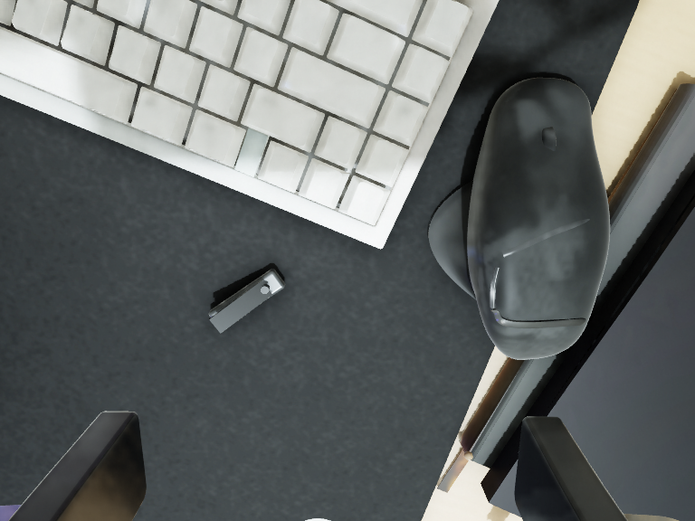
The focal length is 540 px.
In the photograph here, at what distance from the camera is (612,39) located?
9.64 inches

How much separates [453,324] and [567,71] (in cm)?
13.3

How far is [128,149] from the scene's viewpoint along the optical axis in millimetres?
251

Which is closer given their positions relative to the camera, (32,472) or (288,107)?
(288,107)

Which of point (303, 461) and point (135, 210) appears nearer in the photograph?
point (135, 210)

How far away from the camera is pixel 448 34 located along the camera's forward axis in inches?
8.00

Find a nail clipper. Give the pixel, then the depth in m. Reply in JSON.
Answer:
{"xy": [231, 307], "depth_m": 0.258}

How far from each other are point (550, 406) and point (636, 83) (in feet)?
0.524

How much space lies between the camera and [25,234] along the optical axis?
26.0cm

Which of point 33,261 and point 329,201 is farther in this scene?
point 33,261

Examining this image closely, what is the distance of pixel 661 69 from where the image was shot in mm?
252

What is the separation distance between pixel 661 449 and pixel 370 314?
0.160 meters

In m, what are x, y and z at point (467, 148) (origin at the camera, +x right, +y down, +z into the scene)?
(0.057, -0.053, 0.256)

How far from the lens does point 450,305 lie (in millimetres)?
276

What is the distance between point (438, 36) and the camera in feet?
0.669

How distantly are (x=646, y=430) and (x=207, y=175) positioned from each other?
24.4cm

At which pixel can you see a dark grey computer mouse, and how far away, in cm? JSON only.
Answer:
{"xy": [529, 260], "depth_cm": 22.1}

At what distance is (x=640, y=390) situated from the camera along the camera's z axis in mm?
259

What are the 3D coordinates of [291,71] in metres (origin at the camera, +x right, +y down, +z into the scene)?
(-0.022, -0.075, 0.212)
